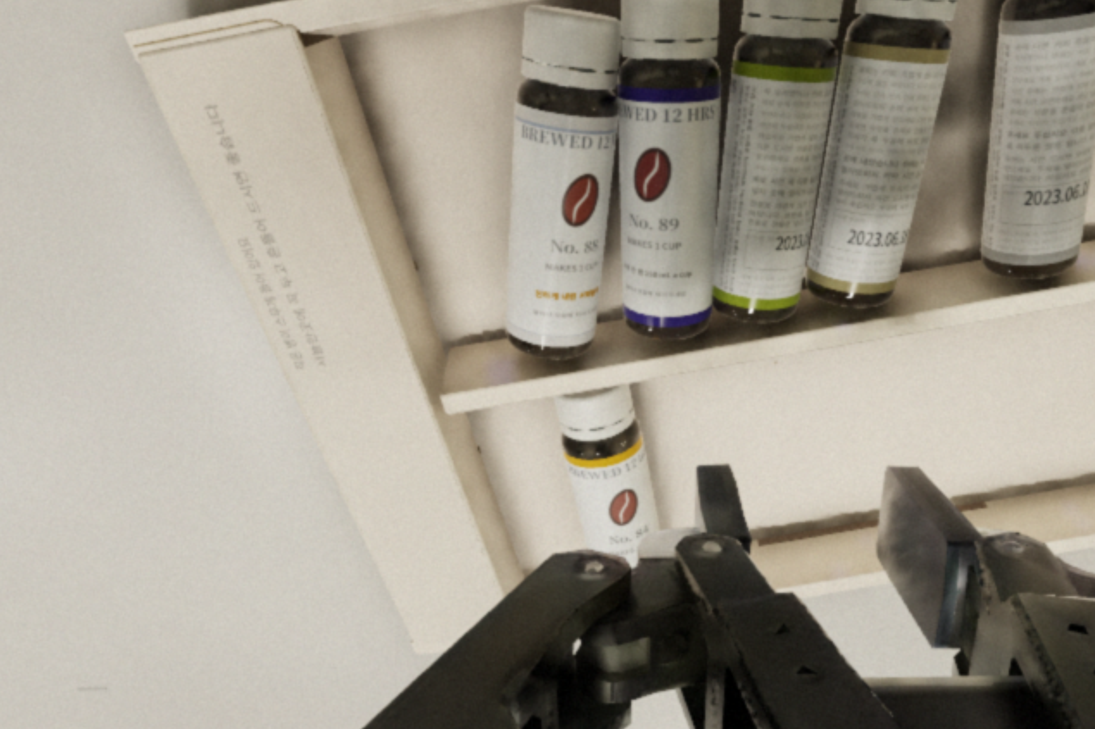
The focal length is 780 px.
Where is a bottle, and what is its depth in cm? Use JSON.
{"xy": [778, 180], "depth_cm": 18.1}
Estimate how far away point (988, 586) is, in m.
0.114
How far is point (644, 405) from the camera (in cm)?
23.8
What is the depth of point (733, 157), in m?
0.183
